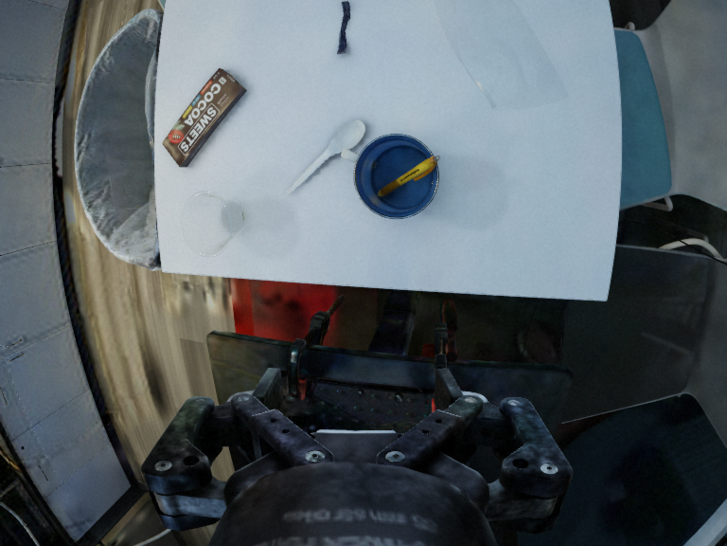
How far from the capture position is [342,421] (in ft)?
1.674

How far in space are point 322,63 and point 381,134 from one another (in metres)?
0.141

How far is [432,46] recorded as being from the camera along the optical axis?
1.362 feet

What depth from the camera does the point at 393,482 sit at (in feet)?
0.209

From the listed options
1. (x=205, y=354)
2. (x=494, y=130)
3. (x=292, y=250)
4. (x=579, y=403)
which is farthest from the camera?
(x=205, y=354)

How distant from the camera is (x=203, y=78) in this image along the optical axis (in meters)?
0.490

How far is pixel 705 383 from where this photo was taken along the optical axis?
60.6 cm

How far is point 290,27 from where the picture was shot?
0.444m

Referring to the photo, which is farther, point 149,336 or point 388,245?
point 149,336

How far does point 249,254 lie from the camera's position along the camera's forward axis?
1.798ft

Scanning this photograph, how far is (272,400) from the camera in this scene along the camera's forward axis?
167mm

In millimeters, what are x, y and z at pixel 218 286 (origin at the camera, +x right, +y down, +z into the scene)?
(-612, 58, 1416)

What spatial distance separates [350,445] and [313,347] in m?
0.407

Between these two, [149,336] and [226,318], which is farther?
[149,336]

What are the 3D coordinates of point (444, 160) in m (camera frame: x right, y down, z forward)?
(0.108, -0.150, 0.453)

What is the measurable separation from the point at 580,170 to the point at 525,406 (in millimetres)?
414

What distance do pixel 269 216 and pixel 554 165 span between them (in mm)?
420
